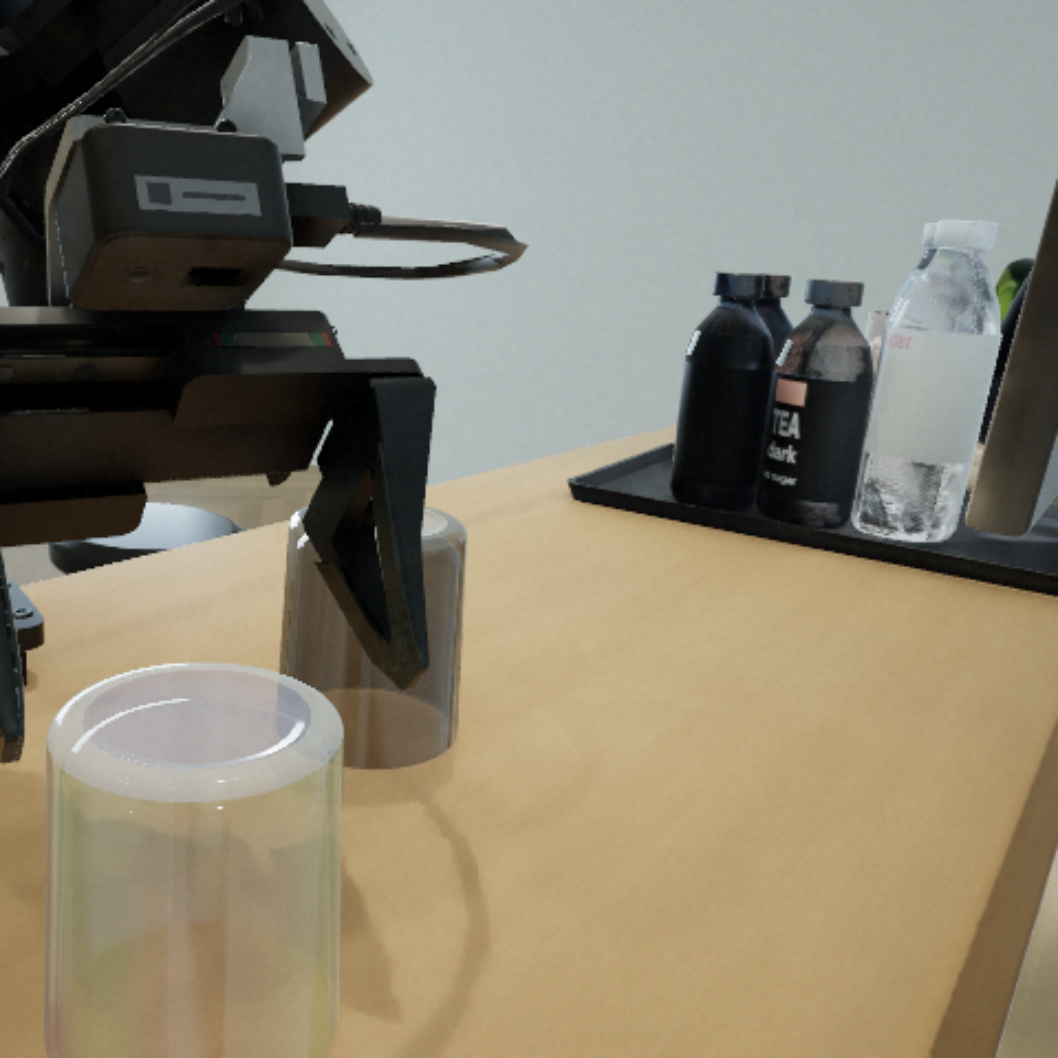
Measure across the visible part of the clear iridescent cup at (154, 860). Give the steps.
True size ≈ 6.4 cm
Endpoints: (46, 860), (341, 860)
Apparent size = 341 - 46 = 295 px
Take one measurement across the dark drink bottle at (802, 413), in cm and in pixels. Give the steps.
True size ≈ 6.7 cm
Endpoints: (767, 408), (865, 422)
Apparent size = √((865 - 767)² + (422 - 408)²) = 99 px
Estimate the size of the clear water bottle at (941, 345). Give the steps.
True size ≈ 21.7 cm
Endpoints: (898, 539), (969, 220)
Apparent size = √((969 - 898)² + (539 - 220)²) = 327 px
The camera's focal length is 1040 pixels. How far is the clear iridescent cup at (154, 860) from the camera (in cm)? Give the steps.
Distance from the camera = focal length × true size / apparent size = 1040 × 6.4 / 295 = 22.6 cm
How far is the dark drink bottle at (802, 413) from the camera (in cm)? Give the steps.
Distance from the camera = focal length × true size / apparent size = 1040 × 6.7 / 99 = 70.4 cm
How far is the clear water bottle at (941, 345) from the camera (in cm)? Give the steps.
Distance from the camera = focal length × true size / apparent size = 1040 × 21.7 / 327 = 69.0 cm
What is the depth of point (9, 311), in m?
0.254
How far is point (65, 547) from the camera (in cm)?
137.9
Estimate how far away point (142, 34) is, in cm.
29.7
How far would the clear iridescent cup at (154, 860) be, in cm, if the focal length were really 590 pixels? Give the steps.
Distance from the camera = focal length × true size / apparent size = 590 × 6.4 / 295 = 12.8 cm
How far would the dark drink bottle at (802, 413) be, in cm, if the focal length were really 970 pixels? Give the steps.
Distance from the camera = focal length × true size / apparent size = 970 × 6.7 / 99 = 65.6 cm
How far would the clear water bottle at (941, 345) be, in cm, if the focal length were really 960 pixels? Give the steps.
Distance from the camera = focal length × true size / apparent size = 960 × 21.7 / 327 = 63.7 cm
